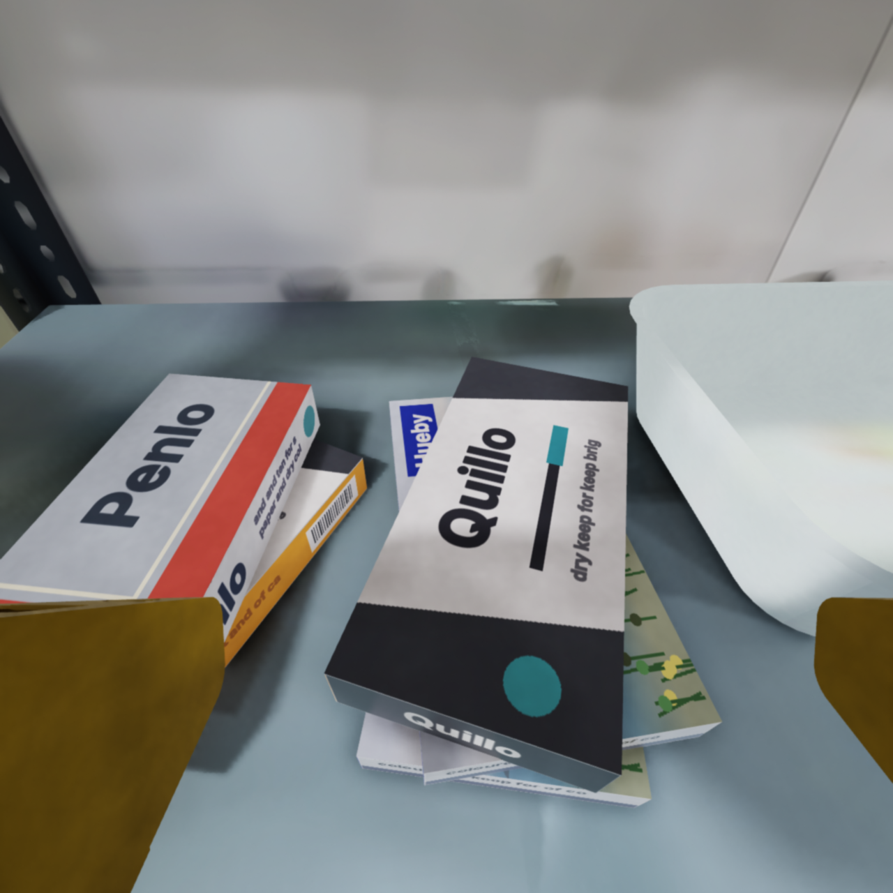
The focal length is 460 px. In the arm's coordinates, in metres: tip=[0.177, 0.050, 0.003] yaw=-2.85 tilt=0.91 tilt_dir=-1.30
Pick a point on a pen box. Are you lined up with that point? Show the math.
Pen box: at (338, 479)
Spot straight below the gripper: (489, 725)
Offset right in the picture ≈ -0.058 m
Offset up in the picture ≈ 0.103 m
Picture right, in the arm's axes = (cos(yaw), sin(yaw)) = (cos(-2.85), sin(-2.85)) = (-0.958, -0.287)
Picture up, in the arm's axes = (-sin(yaw), cos(yaw)) = (0.287, -0.958)
Move = offset right × picture right + offset up × picture up = -0.058 × (-0.958, -0.287) + 0.103 × (0.287, -0.958) = (0.085, -0.082) m
New position = tip + move = (0.177, 0.050) + (0.085, -0.082) = (0.262, -0.032) m
Length of the move = √(0.085² + (-0.082)²) = 0.118 m
Lined up (within 0.02 m)? 0.118 ≥ 0.02, so no
